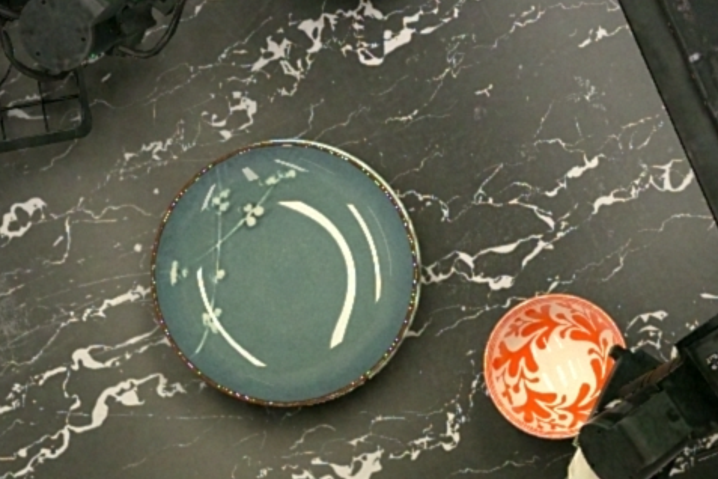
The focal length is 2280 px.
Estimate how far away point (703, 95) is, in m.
1.902
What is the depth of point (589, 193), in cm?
189.2
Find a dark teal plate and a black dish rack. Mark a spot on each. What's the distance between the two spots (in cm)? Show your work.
Dark teal plate: at (258, 314), depth ≈ 183.6 cm
Black dish rack: at (83, 98), depth ≈ 182.0 cm
Offset across the image ≈ 22.0 cm
Depth offset = 183.6 - 182.0 = 1.6 cm
Straight-line distance = √(offset across the image² + depth offset²) = √(22.0² + 1.6²) = 22.1 cm
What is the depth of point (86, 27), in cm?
163.5
